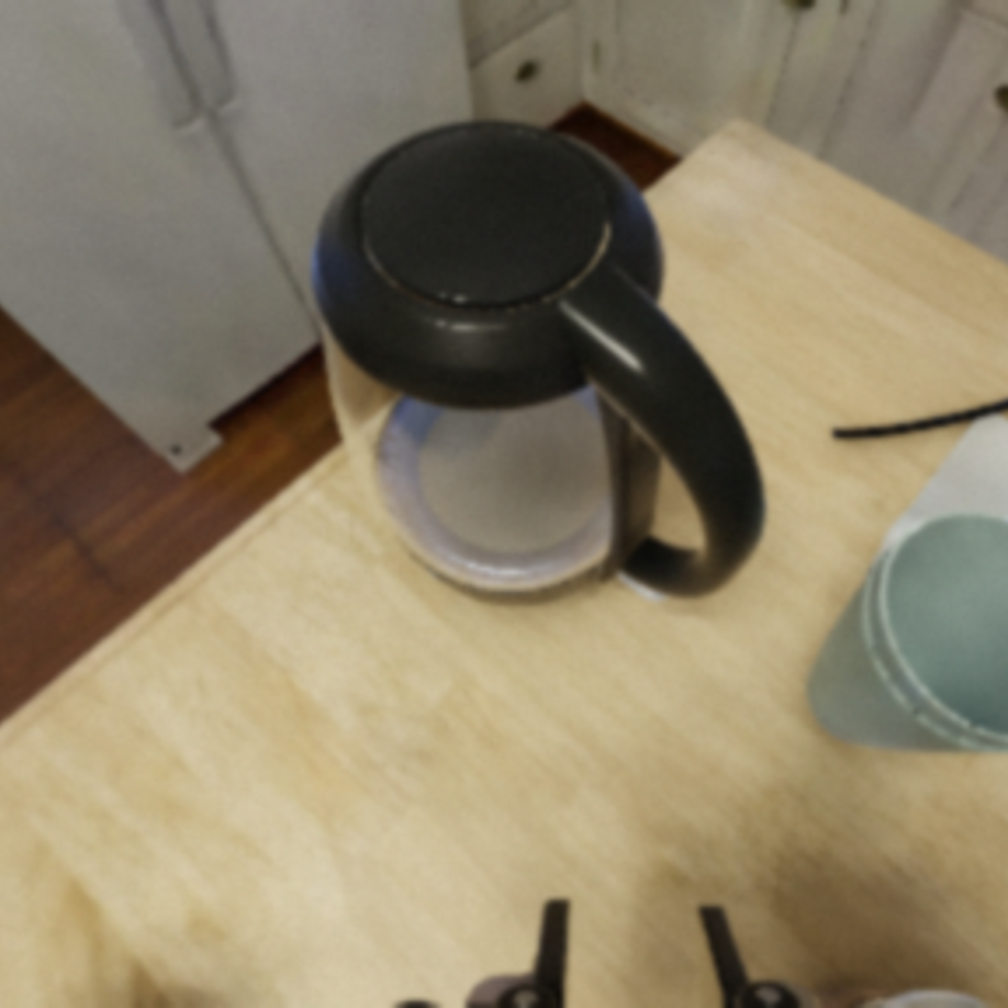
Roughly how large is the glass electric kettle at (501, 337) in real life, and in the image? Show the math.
Actual size ≈ 22.1 cm
Endpoints: (413, 135), (608, 583)
Size in the image = √((608 - 413)² + (583 - 135)²) = 489 px
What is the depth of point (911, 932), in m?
0.336
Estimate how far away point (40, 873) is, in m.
0.333
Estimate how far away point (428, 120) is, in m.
1.327
